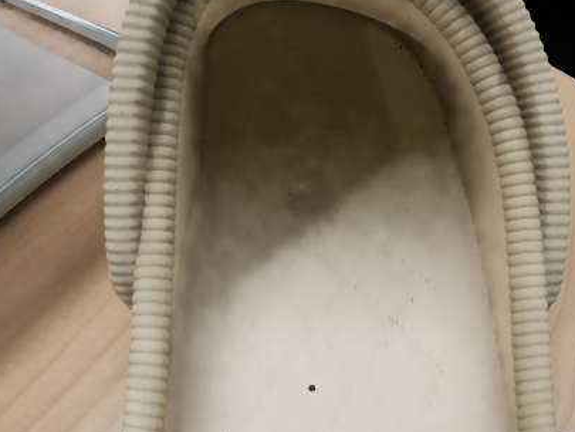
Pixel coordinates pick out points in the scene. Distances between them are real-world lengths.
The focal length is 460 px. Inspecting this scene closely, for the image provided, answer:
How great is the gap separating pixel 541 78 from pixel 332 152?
0.083 meters

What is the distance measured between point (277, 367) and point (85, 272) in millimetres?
89

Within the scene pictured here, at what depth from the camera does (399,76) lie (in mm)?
180

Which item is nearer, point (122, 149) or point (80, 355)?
point (122, 149)

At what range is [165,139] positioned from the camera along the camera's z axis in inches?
3.16

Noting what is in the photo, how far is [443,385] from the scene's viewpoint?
9.0cm

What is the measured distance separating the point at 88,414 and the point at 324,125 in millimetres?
122

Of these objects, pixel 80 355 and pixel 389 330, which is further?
pixel 80 355

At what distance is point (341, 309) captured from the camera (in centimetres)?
10.6

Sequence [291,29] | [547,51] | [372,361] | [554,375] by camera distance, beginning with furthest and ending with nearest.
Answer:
[547,51] > [291,29] > [554,375] > [372,361]

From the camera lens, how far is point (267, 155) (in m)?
0.148

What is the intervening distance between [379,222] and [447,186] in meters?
0.027

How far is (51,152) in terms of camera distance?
0.172m

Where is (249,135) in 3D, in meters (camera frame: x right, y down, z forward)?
(-0.013, -0.027, 0.155)

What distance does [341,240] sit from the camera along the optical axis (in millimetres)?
122

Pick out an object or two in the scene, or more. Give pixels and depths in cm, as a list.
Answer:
- beige clog (308, 71): 18.1 cm

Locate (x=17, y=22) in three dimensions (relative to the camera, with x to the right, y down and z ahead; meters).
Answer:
(-0.196, -0.147, 0.280)

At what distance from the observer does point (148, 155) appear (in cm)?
8.0
